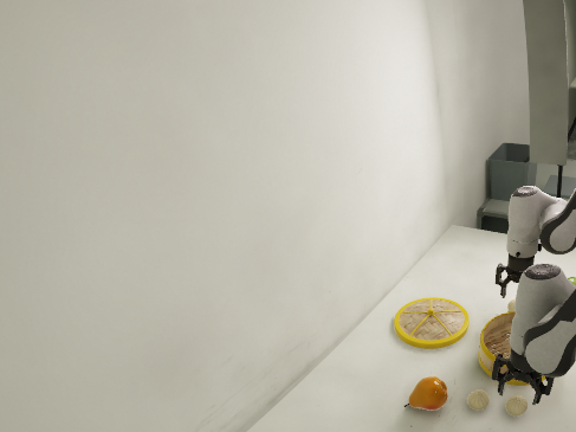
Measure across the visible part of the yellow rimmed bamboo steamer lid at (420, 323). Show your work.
Real size: about 21.5 cm
Endpoints: (393, 323), (469, 323)
Size in pixels = 469 - 393 = 76 px
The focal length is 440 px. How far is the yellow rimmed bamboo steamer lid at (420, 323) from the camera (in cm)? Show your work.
Distance = focal length * real size / size in pixels = 440 * 21.5 / 76 = 124.5 cm
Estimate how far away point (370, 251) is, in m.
1.270
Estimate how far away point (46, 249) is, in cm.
56.1
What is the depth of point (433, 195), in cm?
157.4
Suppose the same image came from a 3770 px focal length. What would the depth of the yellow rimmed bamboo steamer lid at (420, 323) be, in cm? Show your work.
Distance = focal length * real size / size in pixels = 3770 * 21.5 / 76 = 1066.5 cm
